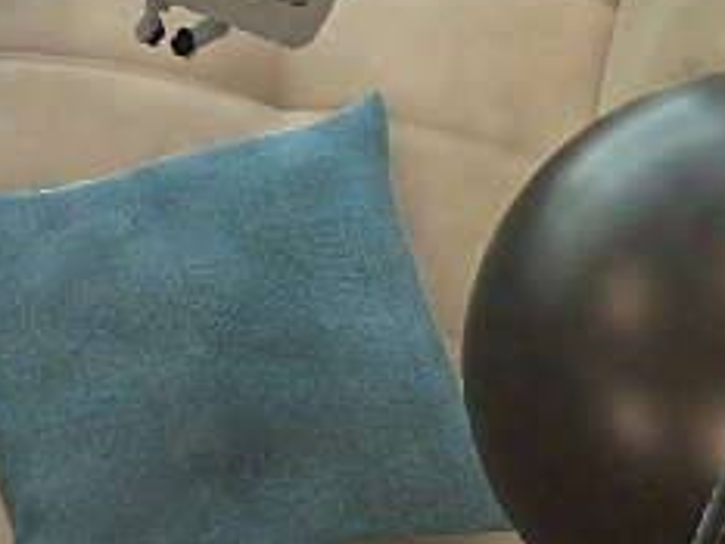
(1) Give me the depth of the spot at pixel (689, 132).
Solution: About 164 centimeters
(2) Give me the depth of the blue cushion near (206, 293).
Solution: About 241 centimeters
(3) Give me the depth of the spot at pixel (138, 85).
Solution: About 266 centimeters
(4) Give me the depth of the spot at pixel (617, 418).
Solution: About 157 centimeters
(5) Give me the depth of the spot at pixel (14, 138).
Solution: About 263 centimeters
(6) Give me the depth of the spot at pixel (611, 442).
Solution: About 157 centimeters
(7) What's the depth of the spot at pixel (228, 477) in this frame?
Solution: About 237 centimeters
